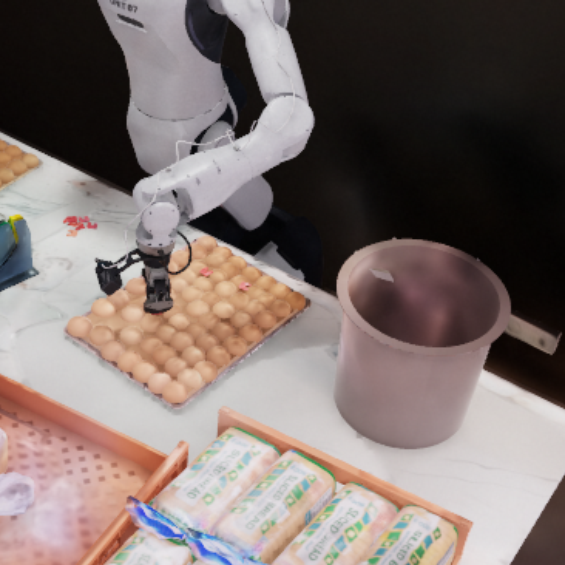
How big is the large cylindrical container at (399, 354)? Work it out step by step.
Physical size ~ 40.7 cm
Edges: (419, 449), (425, 241)
Size in pixels = sqrt((425 - 419)**2 + (449 - 241)**2) = 208 px
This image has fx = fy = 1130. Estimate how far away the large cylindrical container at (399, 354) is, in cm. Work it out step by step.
Distance = focal length * physical size / size in pixels = 1130 * 40.7 / 208 = 221.1 cm
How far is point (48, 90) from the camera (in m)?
3.83
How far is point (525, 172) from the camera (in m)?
2.98
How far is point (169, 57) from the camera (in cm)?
246.5
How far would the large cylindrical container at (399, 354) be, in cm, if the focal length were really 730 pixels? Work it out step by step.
Distance = focal length * physical size / size in pixels = 730 * 40.7 / 208 = 142.8 cm
